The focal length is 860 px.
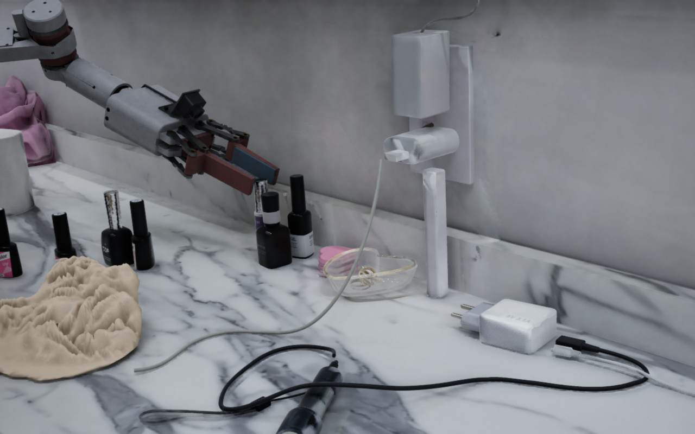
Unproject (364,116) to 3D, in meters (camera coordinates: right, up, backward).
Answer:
(0.018, 0.106, -0.911)

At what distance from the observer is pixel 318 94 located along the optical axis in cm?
95.8

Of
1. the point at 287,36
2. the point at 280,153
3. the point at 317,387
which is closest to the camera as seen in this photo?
the point at 317,387

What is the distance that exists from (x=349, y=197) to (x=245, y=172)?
120 millimetres

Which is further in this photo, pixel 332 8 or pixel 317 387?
pixel 332 8

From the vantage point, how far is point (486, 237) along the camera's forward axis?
82.3 cm

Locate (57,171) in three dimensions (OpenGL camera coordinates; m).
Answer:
(-0.475, 0.074, -1.415)

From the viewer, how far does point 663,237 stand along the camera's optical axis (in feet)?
2.253

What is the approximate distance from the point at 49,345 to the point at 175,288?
17.4 cm

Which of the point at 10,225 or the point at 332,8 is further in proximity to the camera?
the point at 10,225

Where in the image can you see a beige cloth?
[43,339]

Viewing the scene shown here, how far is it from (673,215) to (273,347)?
346 millimetres

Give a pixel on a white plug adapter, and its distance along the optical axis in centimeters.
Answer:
(405, 151), 78.5 centimeters

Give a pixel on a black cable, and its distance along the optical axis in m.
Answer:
(302, 386), 0.622 m

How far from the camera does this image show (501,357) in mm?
705

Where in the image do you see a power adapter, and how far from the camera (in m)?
[431,51], 0.771 m

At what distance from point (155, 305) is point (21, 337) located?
0.457ft

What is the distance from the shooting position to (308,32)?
3.099ft

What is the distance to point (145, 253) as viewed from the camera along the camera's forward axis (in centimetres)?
94.2

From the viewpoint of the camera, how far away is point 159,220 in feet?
3.683

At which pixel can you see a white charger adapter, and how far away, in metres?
[509, 331], 0.711 metres

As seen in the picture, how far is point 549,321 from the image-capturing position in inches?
28.34
